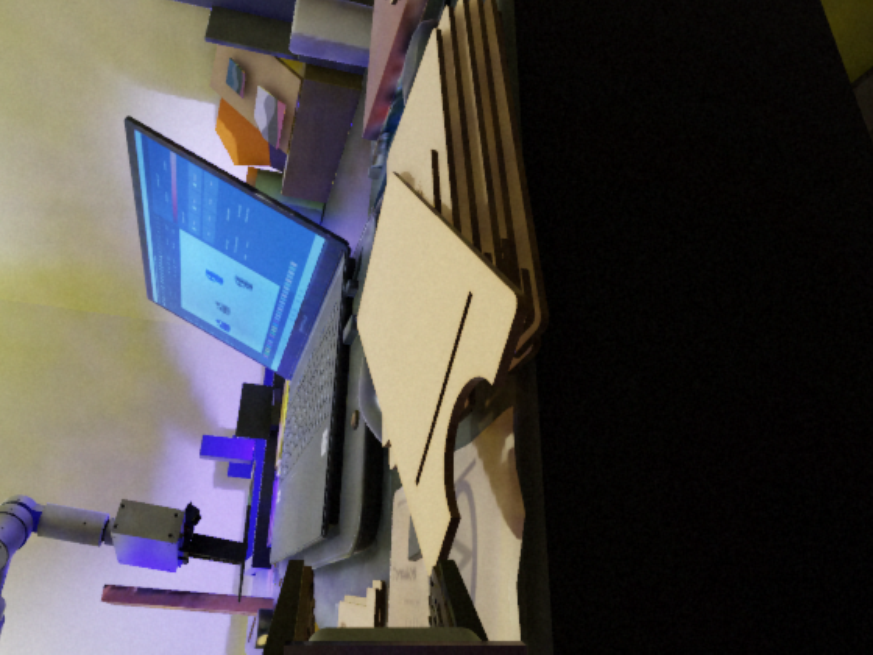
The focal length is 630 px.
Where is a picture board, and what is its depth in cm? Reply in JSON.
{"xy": [261, 94], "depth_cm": 83.3}
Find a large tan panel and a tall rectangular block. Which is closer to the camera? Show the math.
Large tan panel: at (424, 359), depth ≈ 21.7 cm
Tall rectangular block: at (332, 86), depth ≈ 78.6 cm
Comparison: 21.7 < 78.6
Answer: large tan panel
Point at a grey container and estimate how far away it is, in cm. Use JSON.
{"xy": [317, 28], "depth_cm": 65.3}
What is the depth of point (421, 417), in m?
0.211
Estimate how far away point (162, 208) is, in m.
0.644
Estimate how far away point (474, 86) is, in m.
0.272
